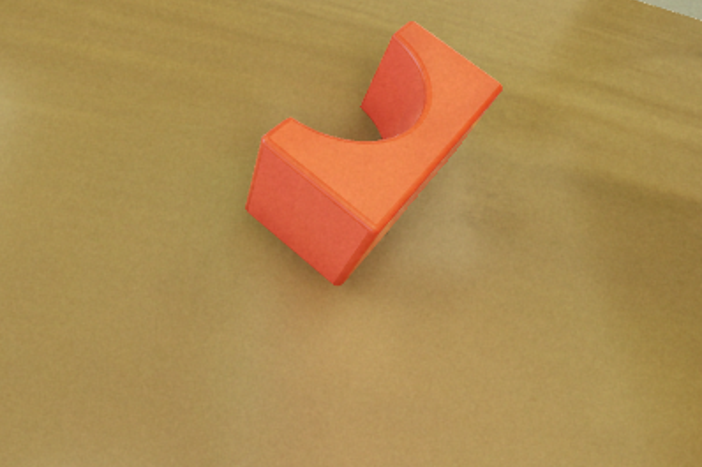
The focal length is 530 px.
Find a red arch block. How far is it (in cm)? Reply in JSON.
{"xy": [344, 192], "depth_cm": 10.1}
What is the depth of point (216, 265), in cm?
11.7
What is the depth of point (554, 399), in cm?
12.2
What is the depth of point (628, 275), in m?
0.149
